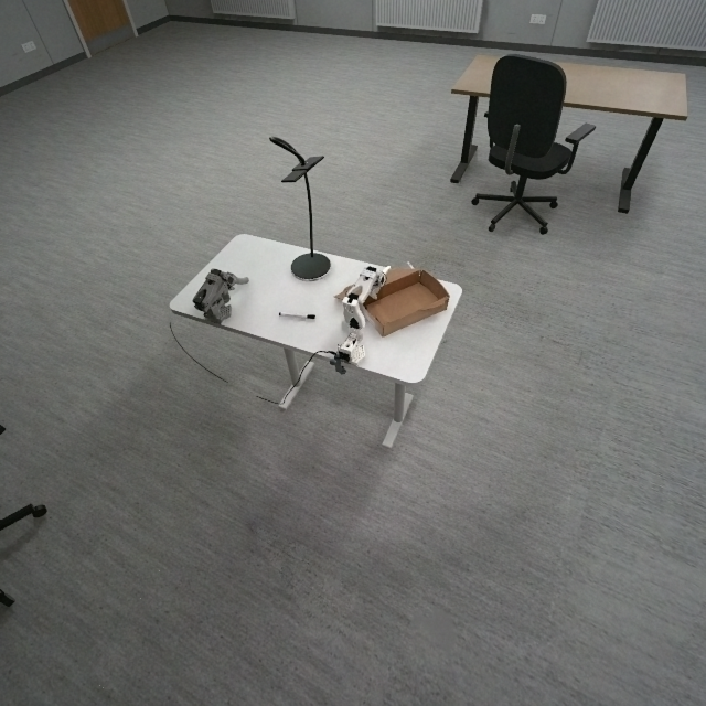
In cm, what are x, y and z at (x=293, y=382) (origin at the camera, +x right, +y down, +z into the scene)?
(-31.7, 15.7, 242.2)

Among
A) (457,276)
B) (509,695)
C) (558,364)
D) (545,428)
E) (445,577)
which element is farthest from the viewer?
(457,276)

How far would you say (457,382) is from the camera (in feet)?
8.062

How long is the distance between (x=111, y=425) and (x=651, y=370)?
291.2 centimetres

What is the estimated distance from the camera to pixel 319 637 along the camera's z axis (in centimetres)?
171.7

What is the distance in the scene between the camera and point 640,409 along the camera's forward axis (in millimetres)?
2296

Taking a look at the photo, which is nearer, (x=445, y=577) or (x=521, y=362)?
(x=445, y=577)

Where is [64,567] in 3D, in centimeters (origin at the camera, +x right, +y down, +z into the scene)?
(-123.1, 91.5, 192.1)

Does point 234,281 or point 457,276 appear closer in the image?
point 234,281

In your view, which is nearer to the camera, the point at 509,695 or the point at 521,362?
the point at 509,695

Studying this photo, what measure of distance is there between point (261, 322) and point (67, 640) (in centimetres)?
144.3

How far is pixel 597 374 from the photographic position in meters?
2.450

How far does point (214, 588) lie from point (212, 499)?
387 mm

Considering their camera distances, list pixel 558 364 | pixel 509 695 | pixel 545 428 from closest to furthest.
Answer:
pixel 509 695, pixel 545 428, pixel 558 364

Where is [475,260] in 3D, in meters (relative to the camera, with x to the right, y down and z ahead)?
(0.851, -0.637, 3.115)

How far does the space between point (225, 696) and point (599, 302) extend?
2.784 m

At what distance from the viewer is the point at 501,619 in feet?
5.669

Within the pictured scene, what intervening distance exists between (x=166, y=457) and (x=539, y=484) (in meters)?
1.798

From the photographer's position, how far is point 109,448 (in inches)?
90.00

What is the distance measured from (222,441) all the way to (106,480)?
0.563 meters

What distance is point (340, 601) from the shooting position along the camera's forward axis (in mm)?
1791

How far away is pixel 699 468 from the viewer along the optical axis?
2.082m

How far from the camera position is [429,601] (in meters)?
1.777
